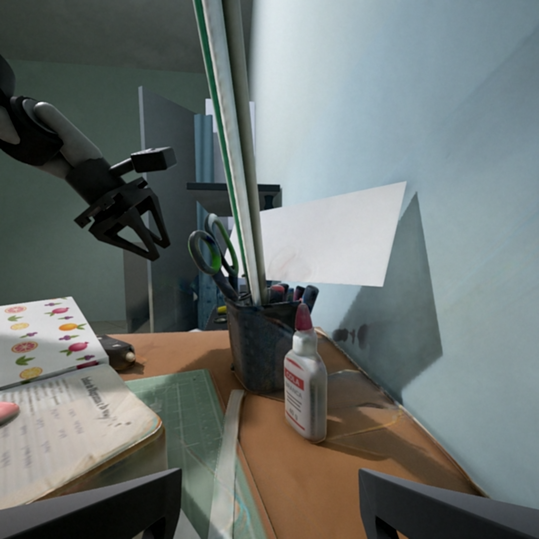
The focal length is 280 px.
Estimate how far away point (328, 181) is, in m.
0.491
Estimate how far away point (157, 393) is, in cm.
29.9
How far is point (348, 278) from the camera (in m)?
0.265
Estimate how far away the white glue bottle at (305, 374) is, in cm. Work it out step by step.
Actual size ≈ 9.1 cm
Opposite edges: (305, 330), (305, 439)
Size in the image = 439 − 330 = 109 px
Depth = focal length × actual size ÷ size in the image = 280 × 9.1 ÷ 109 = 23.4 cm
